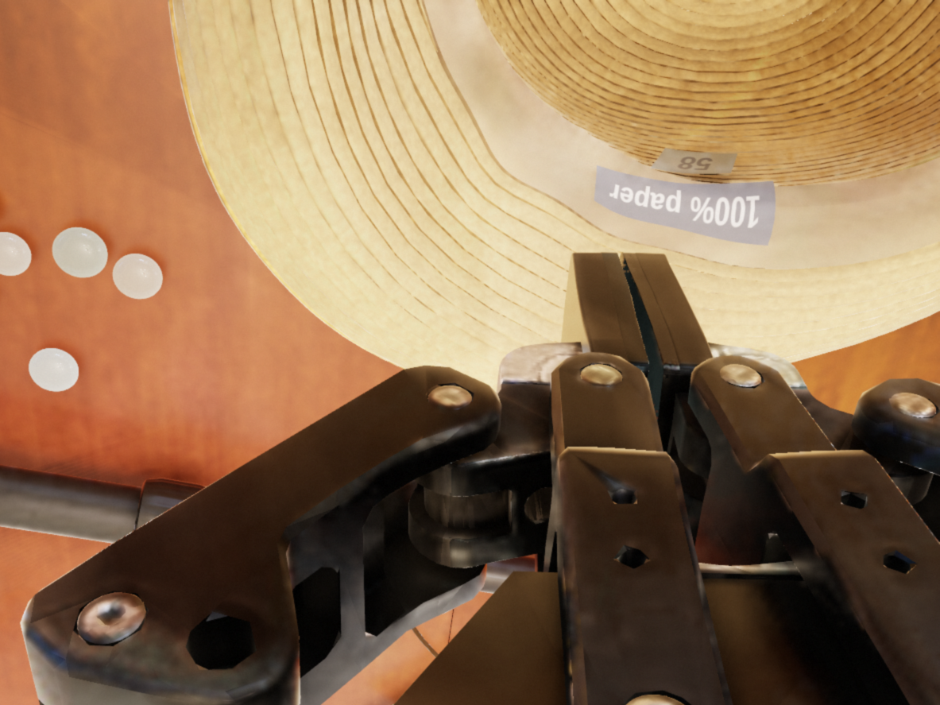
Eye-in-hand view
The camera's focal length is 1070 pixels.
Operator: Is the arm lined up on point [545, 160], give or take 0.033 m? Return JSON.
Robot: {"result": true}
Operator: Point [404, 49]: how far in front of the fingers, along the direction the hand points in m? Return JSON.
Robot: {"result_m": 0.111}
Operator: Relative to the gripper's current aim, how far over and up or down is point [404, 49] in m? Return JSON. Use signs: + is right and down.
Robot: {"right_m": -0.035, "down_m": -0.014}
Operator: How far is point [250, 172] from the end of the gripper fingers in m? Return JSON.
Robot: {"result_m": 0.116}
